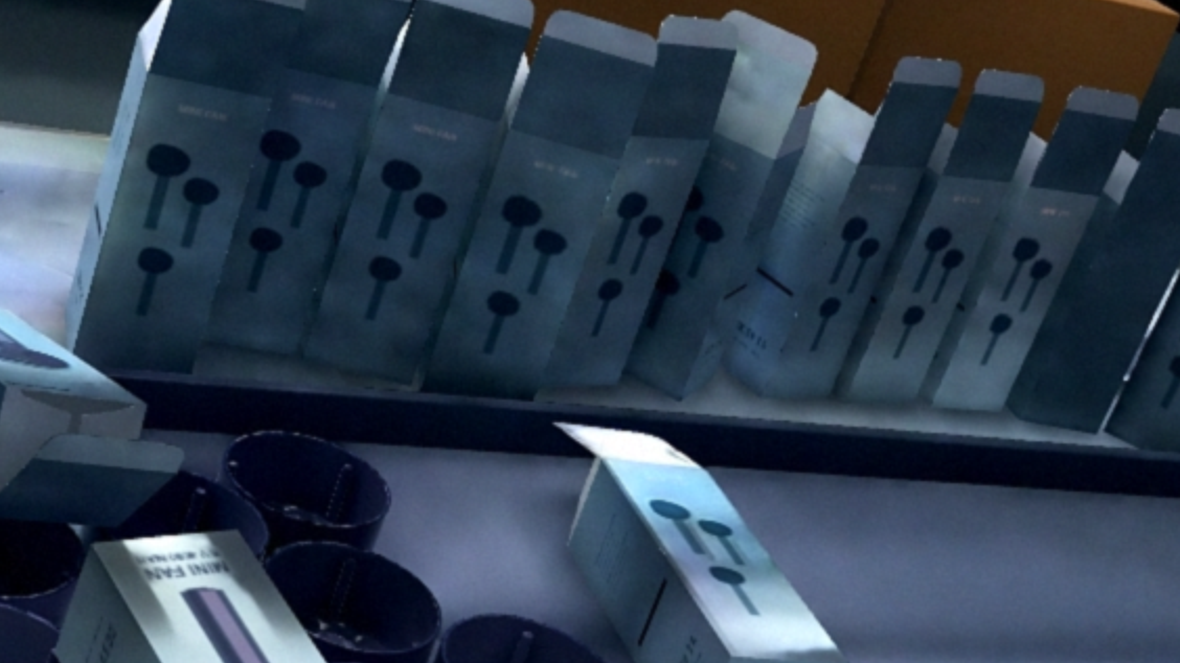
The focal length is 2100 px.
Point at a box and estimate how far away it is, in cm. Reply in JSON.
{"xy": [651, 498], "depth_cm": 114.1}
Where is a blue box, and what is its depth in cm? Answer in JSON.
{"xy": [3, 402], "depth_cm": 92.3}
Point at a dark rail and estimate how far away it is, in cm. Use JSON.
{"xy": [507, 423], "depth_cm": 126.3}
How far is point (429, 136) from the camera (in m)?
1.221
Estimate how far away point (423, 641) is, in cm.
101.4
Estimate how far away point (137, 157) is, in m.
1.135
